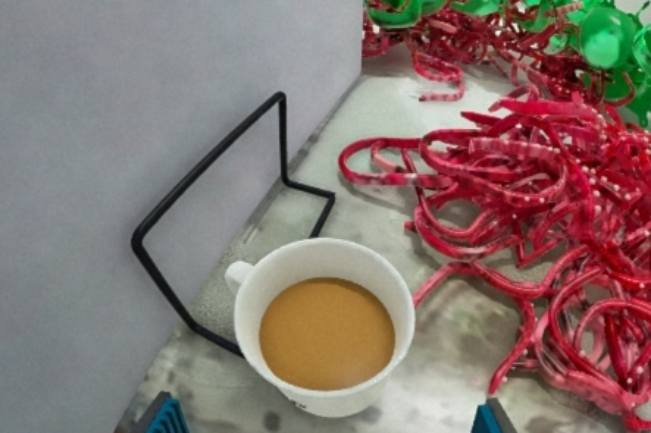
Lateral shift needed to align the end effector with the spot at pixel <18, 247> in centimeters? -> 11.8 cm to the left
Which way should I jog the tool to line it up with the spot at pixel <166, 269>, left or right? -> left
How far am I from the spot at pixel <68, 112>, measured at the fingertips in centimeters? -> about 14.6 cm
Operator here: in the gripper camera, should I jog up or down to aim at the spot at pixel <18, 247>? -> up
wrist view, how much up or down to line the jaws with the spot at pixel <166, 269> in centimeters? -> 1.0 cm up
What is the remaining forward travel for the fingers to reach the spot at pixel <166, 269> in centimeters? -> about 10.2 cm
